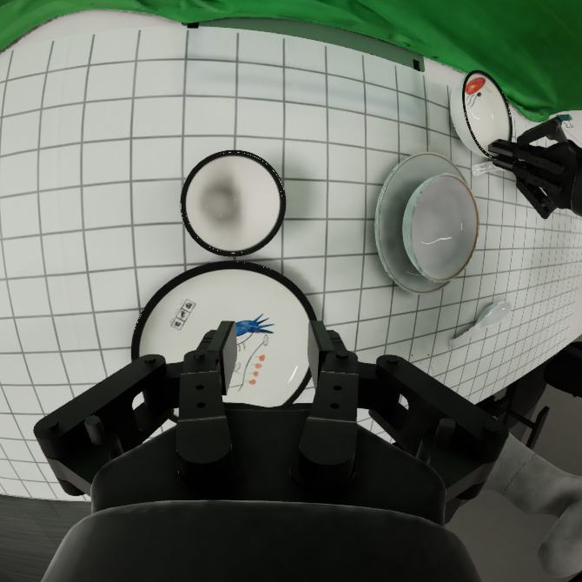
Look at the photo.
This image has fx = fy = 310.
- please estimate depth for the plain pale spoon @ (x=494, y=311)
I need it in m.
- 0.46 metres
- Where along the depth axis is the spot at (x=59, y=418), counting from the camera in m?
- 0.07 metres
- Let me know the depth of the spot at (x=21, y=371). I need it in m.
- 0.24 metres
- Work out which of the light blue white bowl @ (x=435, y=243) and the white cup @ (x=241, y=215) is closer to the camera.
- the white cup
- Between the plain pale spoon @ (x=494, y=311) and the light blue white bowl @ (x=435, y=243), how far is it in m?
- 0.22 metres
